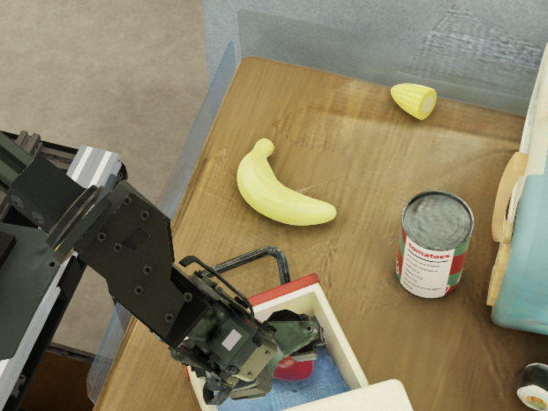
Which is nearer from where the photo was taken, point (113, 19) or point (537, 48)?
point (537, 48)

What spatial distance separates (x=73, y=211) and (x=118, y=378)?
313 millimetres

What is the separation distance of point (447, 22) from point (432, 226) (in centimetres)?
27.0

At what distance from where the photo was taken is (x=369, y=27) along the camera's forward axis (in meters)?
1.019

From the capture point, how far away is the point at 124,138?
70.97 inches

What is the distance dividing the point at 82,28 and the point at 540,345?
1344 millimetres

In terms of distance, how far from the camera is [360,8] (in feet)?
3.297

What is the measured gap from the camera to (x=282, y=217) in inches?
34.88

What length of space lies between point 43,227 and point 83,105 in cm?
131.4

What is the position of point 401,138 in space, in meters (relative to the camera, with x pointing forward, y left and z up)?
(0.953, -0.119, 0.063)

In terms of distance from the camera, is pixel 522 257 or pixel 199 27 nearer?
pixel 522 257

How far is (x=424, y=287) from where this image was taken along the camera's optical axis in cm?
84.2

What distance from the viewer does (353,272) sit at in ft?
2.868

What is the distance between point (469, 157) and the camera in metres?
0.938

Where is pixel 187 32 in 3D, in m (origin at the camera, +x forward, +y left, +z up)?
(1.941, 0.164, 0.329)

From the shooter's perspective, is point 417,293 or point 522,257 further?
point 417,293

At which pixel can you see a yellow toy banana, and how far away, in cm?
(296, 204), 88.4 cm

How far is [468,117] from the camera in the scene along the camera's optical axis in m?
0.964
